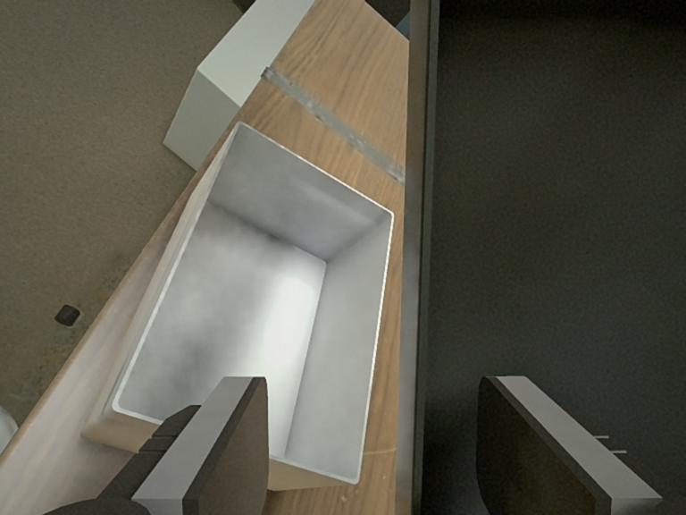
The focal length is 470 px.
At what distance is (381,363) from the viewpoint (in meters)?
0.345

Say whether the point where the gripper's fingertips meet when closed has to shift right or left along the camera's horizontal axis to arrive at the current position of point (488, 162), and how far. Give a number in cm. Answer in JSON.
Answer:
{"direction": "right", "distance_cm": 2.1}

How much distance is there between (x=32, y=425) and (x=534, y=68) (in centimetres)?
24.7

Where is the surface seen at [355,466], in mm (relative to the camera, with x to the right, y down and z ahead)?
(5, 94, 213)

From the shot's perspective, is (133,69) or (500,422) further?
(133,69)

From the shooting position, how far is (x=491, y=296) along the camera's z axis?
0.088 m

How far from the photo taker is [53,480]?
0.696 ft

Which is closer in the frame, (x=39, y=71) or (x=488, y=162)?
(x=488, y=162)

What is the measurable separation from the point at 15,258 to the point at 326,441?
1.055 meters

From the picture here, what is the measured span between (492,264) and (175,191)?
133.0cm

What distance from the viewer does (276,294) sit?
316mm

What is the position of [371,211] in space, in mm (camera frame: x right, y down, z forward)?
(18, -29, 296)

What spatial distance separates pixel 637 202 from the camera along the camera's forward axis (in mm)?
85

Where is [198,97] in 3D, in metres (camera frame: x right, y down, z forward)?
(-0.361, -0.401, 1.176)

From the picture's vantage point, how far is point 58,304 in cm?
103.4

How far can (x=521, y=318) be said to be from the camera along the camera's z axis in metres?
0.088

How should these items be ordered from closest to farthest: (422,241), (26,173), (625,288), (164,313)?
(422,241), (625,288), (164,313), (26,173)

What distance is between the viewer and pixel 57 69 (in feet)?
4.140

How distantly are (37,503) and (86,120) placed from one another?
4.158ft

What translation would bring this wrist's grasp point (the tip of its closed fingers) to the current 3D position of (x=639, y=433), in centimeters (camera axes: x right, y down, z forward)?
(5.1, 0.2, 1.2)

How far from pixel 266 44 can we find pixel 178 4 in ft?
1.796

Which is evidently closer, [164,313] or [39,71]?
[164,313]

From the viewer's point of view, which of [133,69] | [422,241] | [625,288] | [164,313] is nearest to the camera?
[422,241]

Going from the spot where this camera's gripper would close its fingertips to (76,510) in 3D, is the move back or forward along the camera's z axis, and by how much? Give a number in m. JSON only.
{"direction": "back", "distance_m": 0.038}

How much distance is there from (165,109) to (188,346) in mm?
1313

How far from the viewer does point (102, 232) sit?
115.1 centimetres

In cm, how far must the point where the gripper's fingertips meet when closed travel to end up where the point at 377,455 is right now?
25.4
